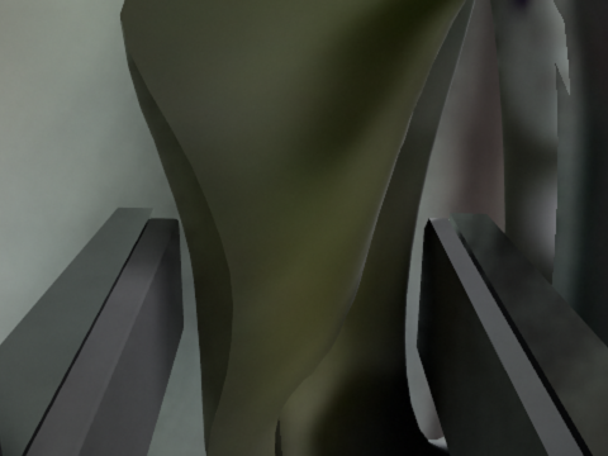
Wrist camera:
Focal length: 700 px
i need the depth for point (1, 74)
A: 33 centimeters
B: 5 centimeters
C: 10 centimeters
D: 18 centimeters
C
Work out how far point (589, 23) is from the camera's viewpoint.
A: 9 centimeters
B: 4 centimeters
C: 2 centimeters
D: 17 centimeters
A
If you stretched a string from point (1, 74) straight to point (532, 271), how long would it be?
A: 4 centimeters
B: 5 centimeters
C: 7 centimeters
C
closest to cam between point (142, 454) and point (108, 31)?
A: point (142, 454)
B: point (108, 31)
A
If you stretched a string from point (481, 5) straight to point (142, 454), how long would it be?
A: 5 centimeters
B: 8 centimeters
B
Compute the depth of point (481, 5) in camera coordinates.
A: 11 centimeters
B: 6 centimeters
A
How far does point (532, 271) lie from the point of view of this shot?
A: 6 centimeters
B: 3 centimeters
A
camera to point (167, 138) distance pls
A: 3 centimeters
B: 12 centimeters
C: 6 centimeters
C
